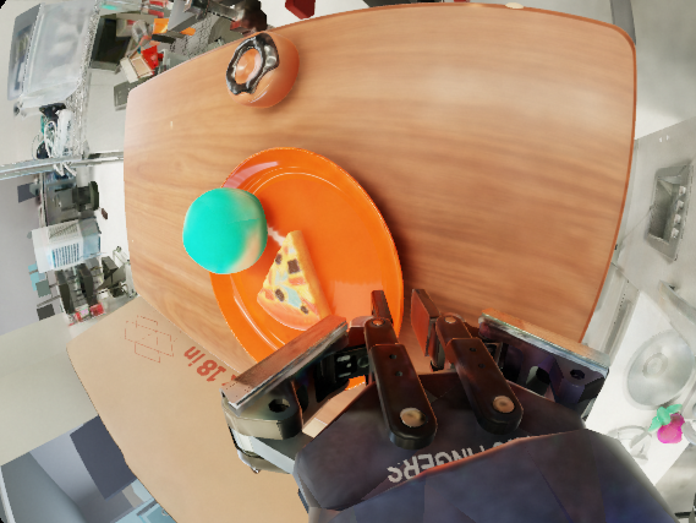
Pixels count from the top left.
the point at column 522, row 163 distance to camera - 5.3 in
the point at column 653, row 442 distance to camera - 11.6 in
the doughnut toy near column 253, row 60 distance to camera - 7.0 in
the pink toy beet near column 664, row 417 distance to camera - 10.7 in
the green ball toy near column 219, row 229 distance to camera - 7.3 in
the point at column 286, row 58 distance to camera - 6.8 in
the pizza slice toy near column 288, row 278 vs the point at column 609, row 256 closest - The point at column 609, row 256
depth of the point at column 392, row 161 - 6.8 in
